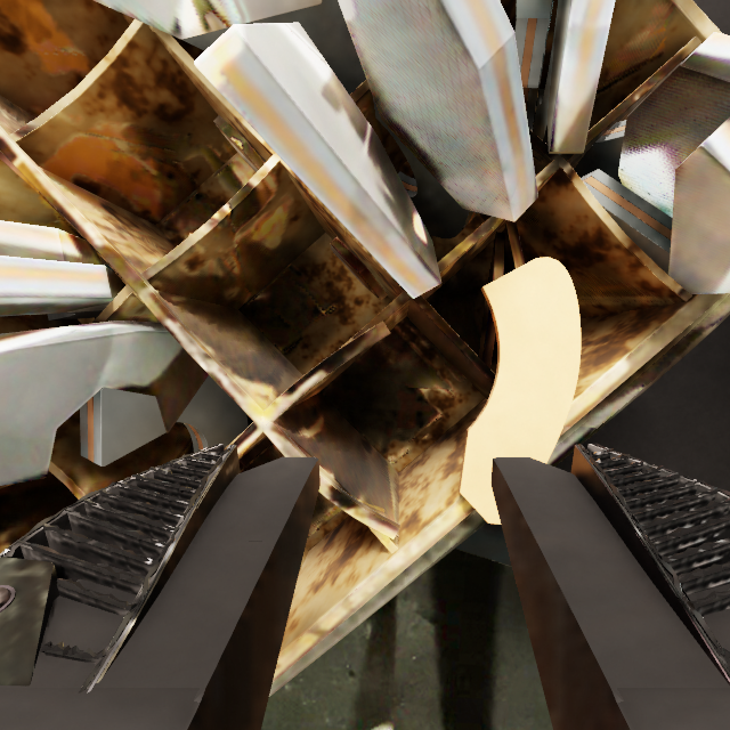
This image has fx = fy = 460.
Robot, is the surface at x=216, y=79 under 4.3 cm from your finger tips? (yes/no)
No.

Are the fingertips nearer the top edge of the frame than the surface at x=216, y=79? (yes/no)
No.

